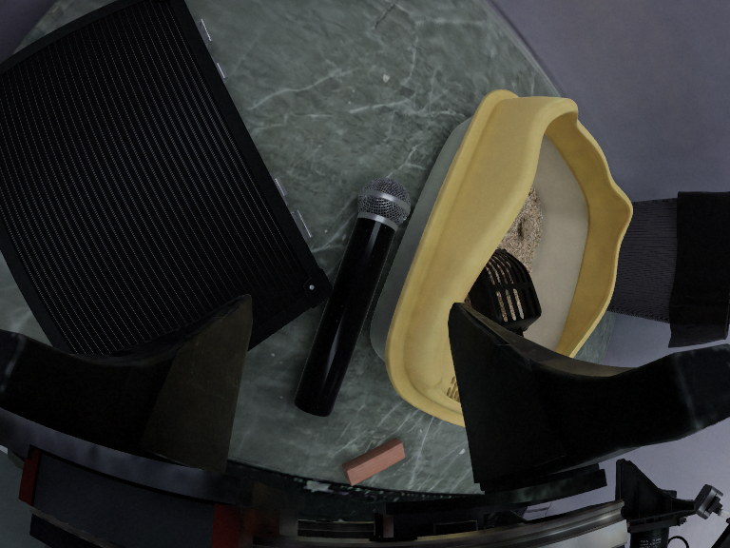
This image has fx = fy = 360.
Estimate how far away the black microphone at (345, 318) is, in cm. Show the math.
True size ≈ 22.4 cm
Endpoints: (313, 414), (392, 179)
Apparent size = √((392 - 313)² + (414 - 179)²) = 248 px
Distance from the camera = focal length · true size / apparent size = 360 · 22.4 / 248 = 32.5 cm
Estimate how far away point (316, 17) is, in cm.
31.0
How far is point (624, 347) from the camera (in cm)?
73.5
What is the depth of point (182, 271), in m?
0.218
